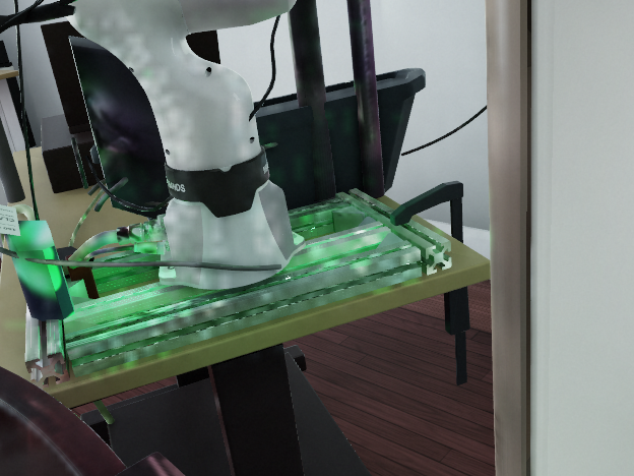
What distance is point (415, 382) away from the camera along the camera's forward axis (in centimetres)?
194.7

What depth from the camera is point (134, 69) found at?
72.4 cm

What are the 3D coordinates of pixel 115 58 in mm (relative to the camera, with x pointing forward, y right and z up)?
(887, -261, 232)

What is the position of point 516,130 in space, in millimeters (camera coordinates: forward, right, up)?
(80, 23, 12)

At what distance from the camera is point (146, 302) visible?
82.2 cm

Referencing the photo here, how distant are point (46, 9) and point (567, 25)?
38.9 centimetres

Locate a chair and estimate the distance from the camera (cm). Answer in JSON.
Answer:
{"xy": [67, 469], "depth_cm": 36.0}

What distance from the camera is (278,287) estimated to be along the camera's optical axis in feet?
2.638

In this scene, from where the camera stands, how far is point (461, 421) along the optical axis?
5.810ft

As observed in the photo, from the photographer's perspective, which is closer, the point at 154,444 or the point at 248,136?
the point at 248,136

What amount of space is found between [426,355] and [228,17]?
5.043 feet

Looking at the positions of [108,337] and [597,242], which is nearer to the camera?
[597,242]

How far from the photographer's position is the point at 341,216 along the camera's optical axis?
1.005 meters

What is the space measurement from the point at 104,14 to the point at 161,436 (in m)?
1.054

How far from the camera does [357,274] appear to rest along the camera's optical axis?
830 millimetres

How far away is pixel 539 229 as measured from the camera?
3.33 inches

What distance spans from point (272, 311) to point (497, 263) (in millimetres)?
724

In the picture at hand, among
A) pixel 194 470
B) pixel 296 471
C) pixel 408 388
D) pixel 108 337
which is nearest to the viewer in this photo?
pixel 108 337
